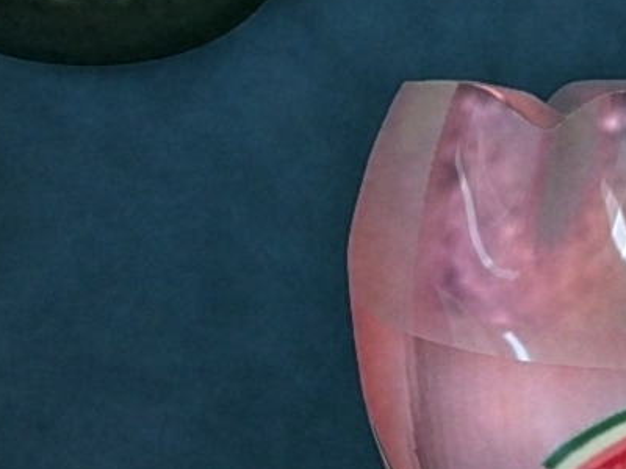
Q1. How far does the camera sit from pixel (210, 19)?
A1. about 129mm

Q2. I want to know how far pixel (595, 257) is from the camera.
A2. about 75mm

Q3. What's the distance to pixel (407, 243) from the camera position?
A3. about 88mm

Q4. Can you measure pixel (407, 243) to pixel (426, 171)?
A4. about 9mm

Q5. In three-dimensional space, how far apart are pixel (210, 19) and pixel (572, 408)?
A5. about 85mm

